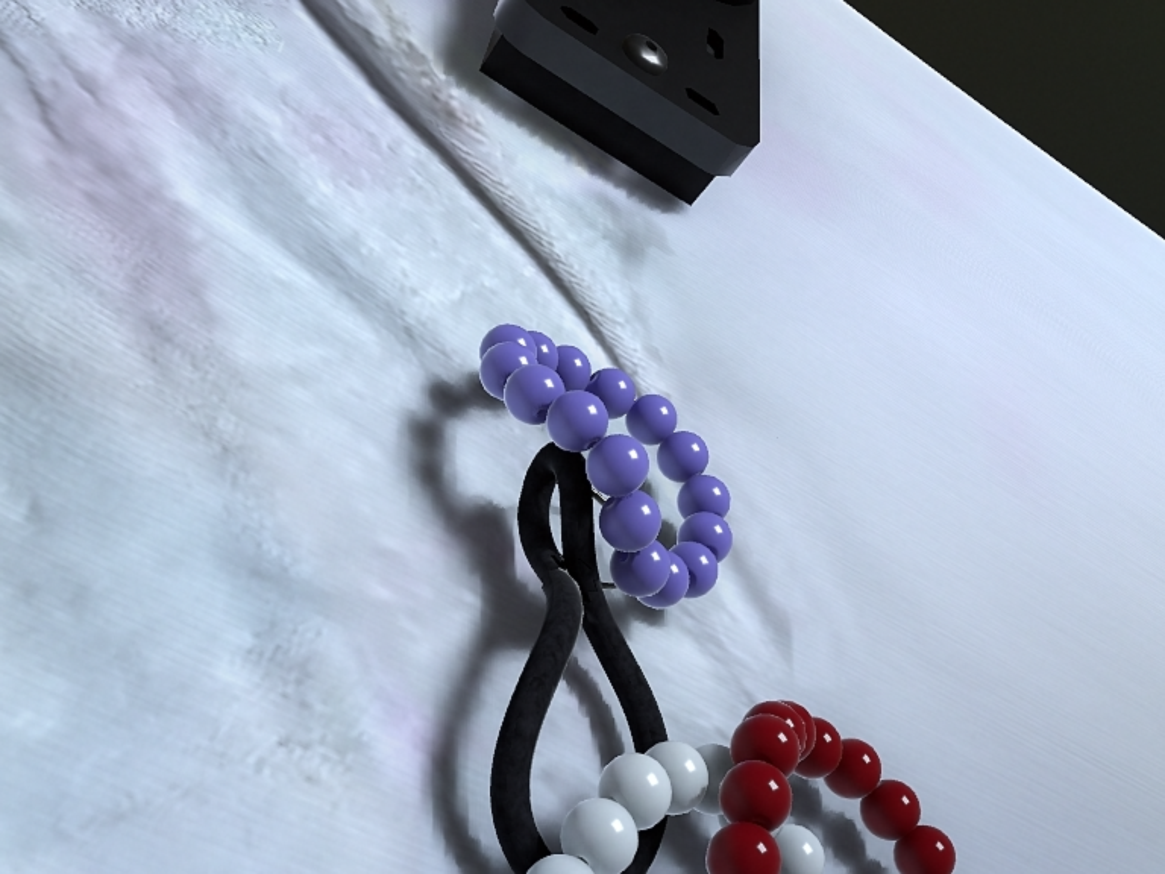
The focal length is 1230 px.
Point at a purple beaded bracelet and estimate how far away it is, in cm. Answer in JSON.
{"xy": [525, 378], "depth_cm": 19.7}
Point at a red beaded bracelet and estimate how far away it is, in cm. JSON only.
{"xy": [771, 736], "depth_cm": 17.6}
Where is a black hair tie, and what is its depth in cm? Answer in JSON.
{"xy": [518, 730], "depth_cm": 16.5}
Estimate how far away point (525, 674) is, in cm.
17.0
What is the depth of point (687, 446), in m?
0.229
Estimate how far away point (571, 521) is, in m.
0.194
